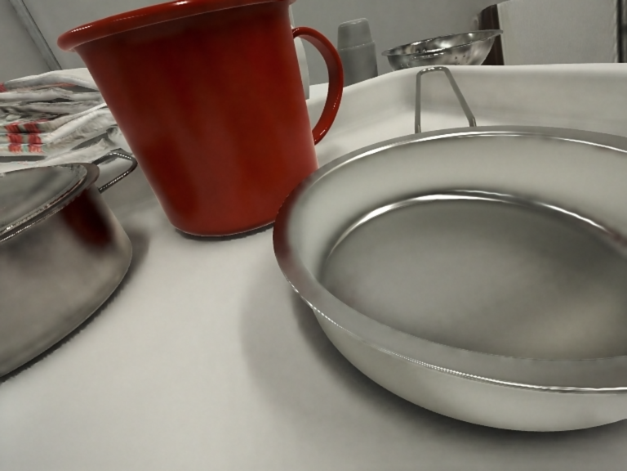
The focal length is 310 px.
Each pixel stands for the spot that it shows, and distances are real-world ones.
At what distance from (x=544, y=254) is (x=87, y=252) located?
0.145 m

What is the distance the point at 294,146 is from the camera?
5.02 inches

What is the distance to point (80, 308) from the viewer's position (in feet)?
0.334

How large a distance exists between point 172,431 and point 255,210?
80 mm

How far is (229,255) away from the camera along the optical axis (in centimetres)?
12.4

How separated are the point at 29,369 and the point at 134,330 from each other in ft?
0.103

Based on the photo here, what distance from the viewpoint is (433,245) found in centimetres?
10.2

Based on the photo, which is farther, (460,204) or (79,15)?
(79,15)

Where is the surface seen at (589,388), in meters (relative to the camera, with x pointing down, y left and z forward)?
(0.018, -0.033, 0.036)

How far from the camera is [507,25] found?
0.800 metres

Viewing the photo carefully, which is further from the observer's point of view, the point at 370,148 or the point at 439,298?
the point at 370,148

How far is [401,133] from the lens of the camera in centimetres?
20.3

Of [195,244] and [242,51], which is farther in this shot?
[195,244]

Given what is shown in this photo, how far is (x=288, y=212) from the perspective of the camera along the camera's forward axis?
87 millimetres

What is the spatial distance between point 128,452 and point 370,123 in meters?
0.226

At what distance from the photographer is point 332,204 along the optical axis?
0.110 m

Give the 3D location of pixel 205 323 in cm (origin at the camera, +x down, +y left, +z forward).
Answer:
(2.7, 3.4, 9.6)
